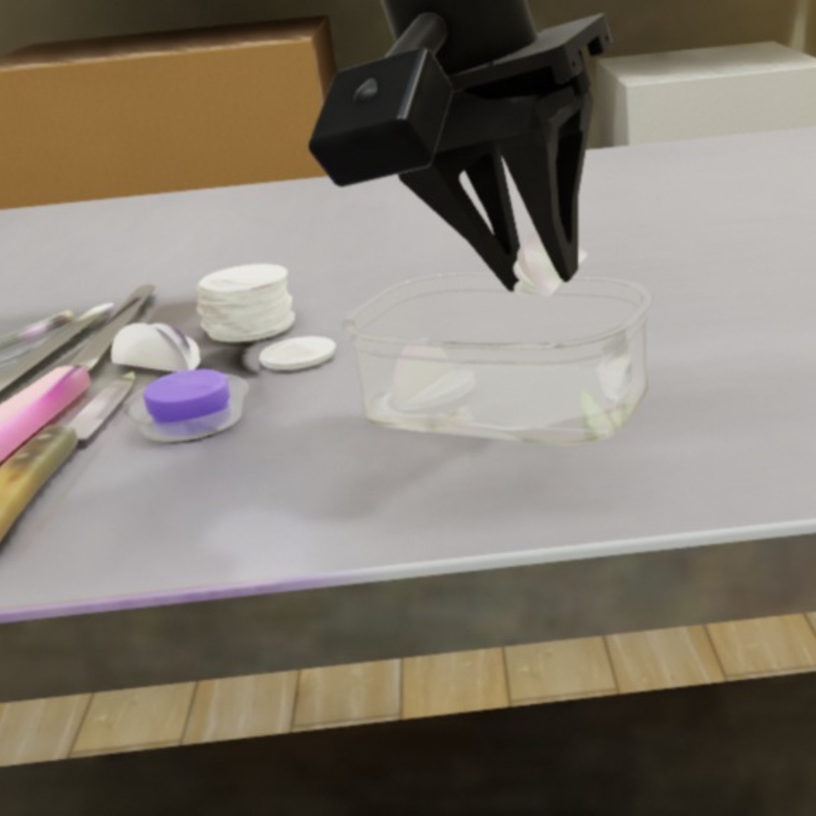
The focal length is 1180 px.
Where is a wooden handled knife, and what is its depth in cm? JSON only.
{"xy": [20, 480], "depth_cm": 50.1}
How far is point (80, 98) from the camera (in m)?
1.479
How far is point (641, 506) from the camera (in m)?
0.459
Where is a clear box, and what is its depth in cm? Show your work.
Pixel: (519, 361)
Edge pixels: (354, 351), (645, 362)
Size in pixels = sqrt((645 - 354)^2 + (362 - 351)^2) = 291 px
Real size ≈ 13.3 cm
Distance = focal length * real size / size in pixels = 1180 * 13.3 / 291 = 53.9 cm
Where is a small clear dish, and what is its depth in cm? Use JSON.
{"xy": [136, 403], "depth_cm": 57.5}
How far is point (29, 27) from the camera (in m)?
1.815
